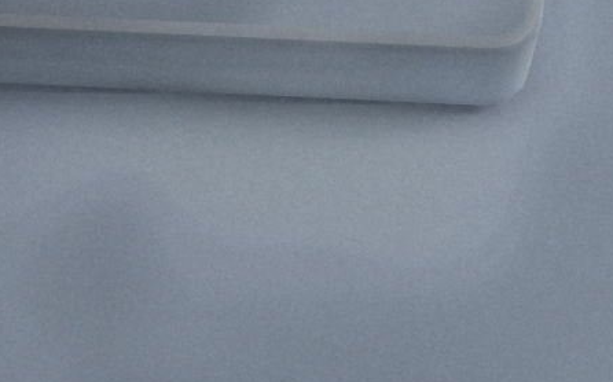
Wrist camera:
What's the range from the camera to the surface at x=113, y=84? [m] Approx. 0.289 m.
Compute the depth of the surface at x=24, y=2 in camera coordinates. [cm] Approx. 26.3 cm.
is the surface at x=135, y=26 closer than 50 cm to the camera Yes.
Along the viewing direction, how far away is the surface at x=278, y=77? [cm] Approx. 27.7 cm.
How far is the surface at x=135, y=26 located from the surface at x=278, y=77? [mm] Approx. 32 mm.
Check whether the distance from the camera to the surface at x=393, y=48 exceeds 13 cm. Yes.
